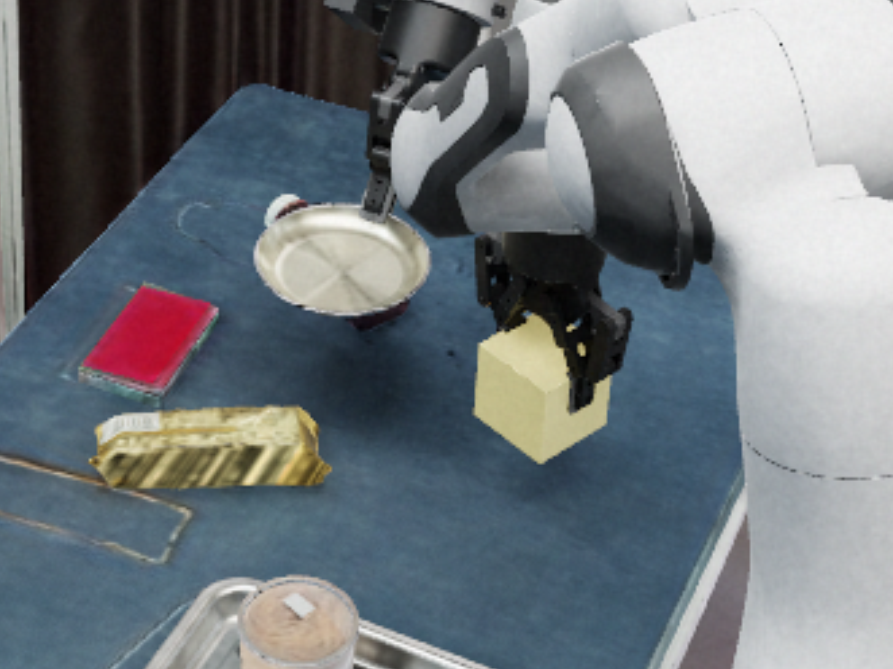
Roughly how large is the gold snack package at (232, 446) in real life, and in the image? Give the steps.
Actual span ≈ 16.9 cm
Edge pixels: (97, 451), (317, 444)
Apparent span = sqrt((317 - 97)^2 + (451 - 444)^2) = 220 px
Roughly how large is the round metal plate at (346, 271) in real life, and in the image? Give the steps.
Actual span ≈ 13.4 cm
Edge pixels: (256, 246), (428, 274)
Apparent span = sqrt((428 - 256)^2 + (274 - 246)^2) = 174 px
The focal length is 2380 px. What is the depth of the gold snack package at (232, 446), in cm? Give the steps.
Distance from the camera = focal length * actual span / apparent span = 2380 * 16.9 / 220 = 182.8 cm
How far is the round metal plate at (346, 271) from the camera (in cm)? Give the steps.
Distance from the camera = focal length * actual span / apparent span = 2380 * 13.4 / 174 = 183.3 cm
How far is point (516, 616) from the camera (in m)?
1.714
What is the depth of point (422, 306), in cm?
201.4
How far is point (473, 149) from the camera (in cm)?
140.2
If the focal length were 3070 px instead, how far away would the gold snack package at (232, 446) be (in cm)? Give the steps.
Distance from the camera = focal length * actual span / apparent span = 3070 * 16.9 / 220 = 235.8 cm
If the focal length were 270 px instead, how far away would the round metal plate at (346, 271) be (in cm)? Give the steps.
Distance from the camera = focal length * actual span / apparent span = 270 * 13.4 / 174 = 20.8 cm
